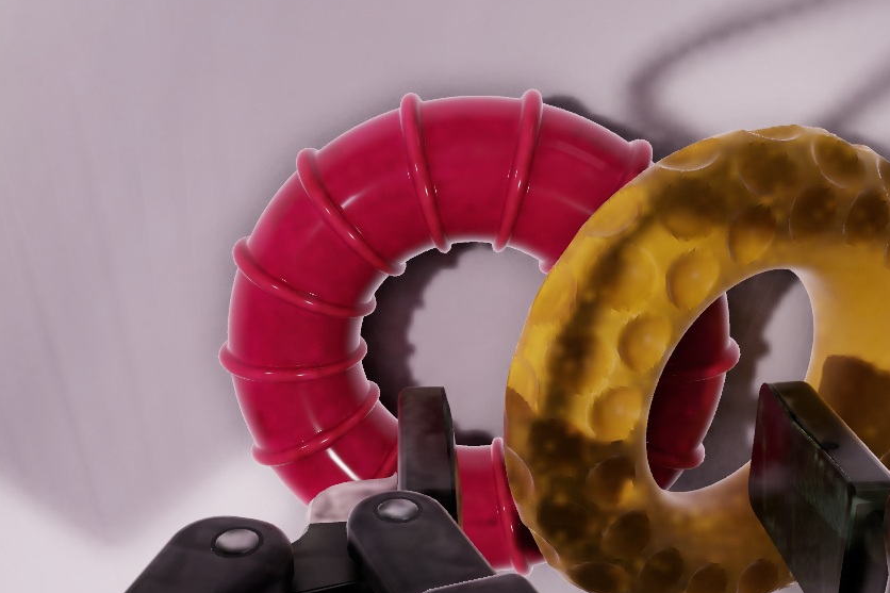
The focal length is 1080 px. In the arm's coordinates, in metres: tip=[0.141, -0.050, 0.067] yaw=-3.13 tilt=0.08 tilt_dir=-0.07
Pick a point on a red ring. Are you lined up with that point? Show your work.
Red ring: at (300, 308)
Spot straight below the gripper: (586, 394)
Offset right in the image ~ -0.051 m
Offset up in the image ~ 0.014 m
Image right, in the arm's axes = (cos(yaw), sin(yaw)) = (cos(-3.13), sin(-3.13)) = (-1.000, -0.012)
Image up, in the arm's axes = (-sin(yaw), cos(yaw)) = (0.012, -1.000)
Move = offset right * image right + offset up * image up = -0.051 * (-1.000, -0.012) + 0.014 * (0.012, -1.000) = (0.051, -0.013) m
Target = tip + move = (0.141, -0.050) + (0.051, -0.013) = (0.192, -0.063) m
Distance to move = sqrt(0.051**2 + (-0.013)**2) = 0.053 m
Lined up (within 0.02 m)? 0.053 >= 0.02, so no
